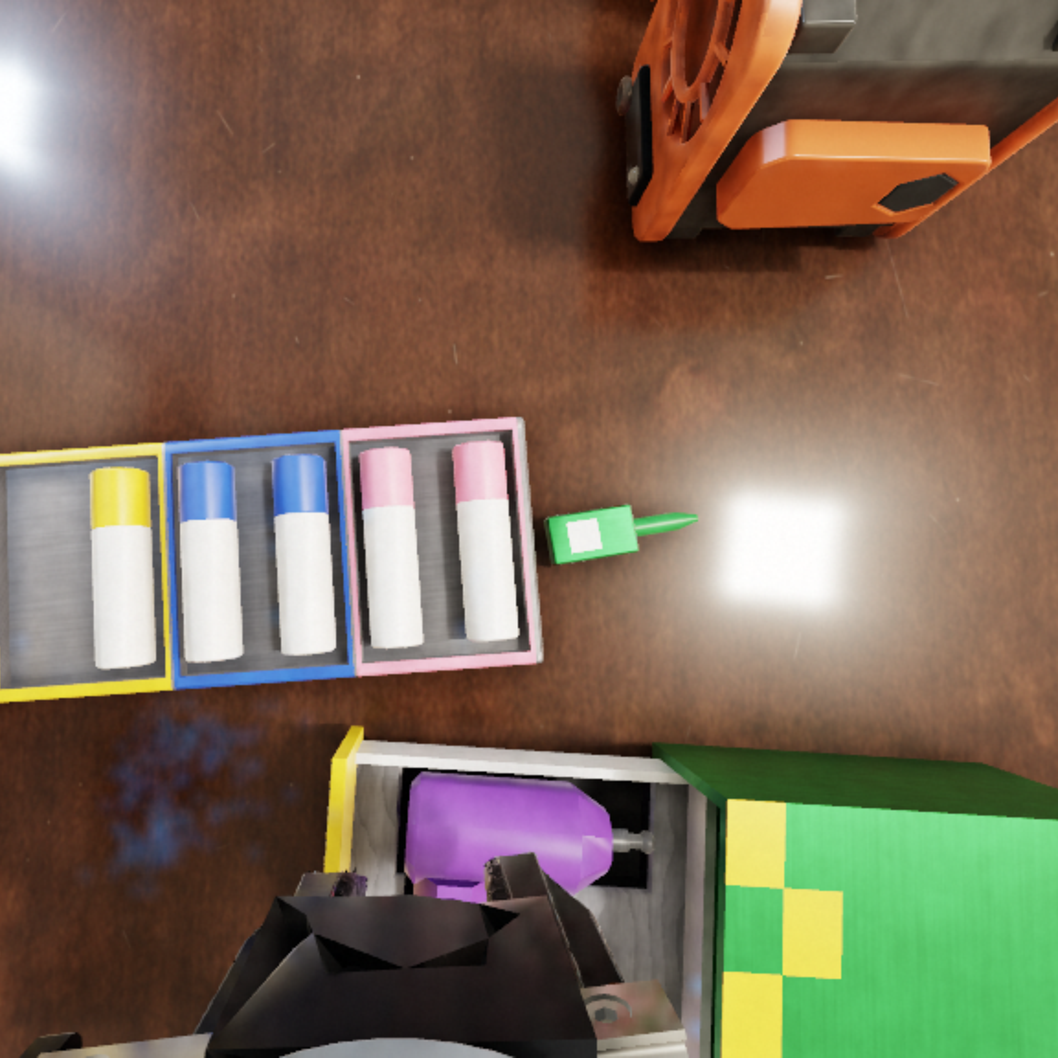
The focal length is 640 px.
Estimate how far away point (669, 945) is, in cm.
19.2
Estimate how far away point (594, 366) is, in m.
0.223
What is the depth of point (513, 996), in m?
0.062
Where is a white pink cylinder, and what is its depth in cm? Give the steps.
Pixel: (397, 585)
Opposite edges: (384, 448), (397, 648)
Apparent span = √((397 − 384)² + (648 − 448)²) = 200 px
Real span ≈ 6.2 cm
Distance = focal length × real span ÷ apparent span = 640 × 6.2 ÷ 200 = 19.8 cm
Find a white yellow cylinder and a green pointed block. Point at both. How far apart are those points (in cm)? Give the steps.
White yellow cylinder: pixel (122, 546), depth ≈ 19.9 cm
Green pointed block: pixel (616, 537), depth ≈ 21.0 cm
Offset across the image ≈ 15.6 cm
Depth offset = 21.0 − 19.9 = 1.1 cm
Total distance = √(offset across the image² + depth offset²) = √(15.6² + 1.1²) = 15.6 cm
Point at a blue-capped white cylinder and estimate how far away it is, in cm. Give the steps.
Pixel: (219, 596)
Opposite edges: (206, 461), (214, 660)
Apparent span = √((214 − 206)² + (660 − 461)²) = 199 px
Real span ≈ 6.1 cm
Distance = focal length × real span ÷ apparent span = 640 × 6.1 ÷ 199 = 19.6 cm
